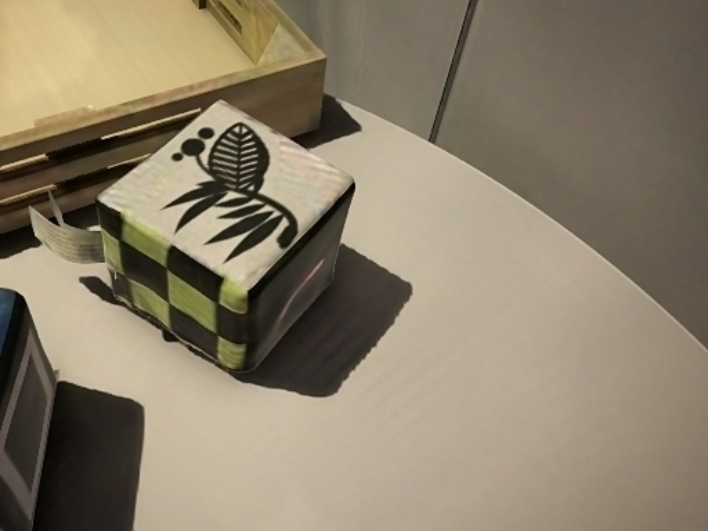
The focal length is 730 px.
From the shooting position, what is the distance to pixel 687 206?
0.58 m

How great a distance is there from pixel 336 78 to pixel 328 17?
8.7 cm

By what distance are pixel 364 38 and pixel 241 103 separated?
62.2cm

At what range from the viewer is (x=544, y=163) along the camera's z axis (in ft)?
2.37

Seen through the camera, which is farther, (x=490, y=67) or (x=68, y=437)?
(x=490, y=67)

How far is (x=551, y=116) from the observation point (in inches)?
27.29

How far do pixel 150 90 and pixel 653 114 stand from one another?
393mm

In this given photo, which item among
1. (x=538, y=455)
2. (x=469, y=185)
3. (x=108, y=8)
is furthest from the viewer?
(x=108, y=8)

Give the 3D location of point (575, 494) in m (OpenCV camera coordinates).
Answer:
(0.099, 0.102, 0.323)

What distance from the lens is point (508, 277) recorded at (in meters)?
0.40

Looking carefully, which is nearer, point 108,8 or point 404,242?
point 404,242

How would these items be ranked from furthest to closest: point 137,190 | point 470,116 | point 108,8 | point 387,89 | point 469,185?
point 387,89, point 470,116, point 108,8, point 469,185, point 137,190

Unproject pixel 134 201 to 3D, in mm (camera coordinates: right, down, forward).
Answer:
(-88, -26, 293)

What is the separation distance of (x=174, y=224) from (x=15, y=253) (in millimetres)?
125

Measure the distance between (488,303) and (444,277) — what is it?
2.7 centimetres

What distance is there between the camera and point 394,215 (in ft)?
1.35

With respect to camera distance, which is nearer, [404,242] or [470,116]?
[404,242]

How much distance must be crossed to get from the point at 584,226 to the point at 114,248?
19.95 inches

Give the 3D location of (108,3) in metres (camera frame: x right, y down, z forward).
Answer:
(-0.166, -0.177, 0.491)

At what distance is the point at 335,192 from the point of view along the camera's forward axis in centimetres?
30.9

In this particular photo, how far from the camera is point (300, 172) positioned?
0.31m

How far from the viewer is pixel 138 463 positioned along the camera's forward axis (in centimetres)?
30.7

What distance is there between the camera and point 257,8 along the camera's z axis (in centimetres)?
43.6
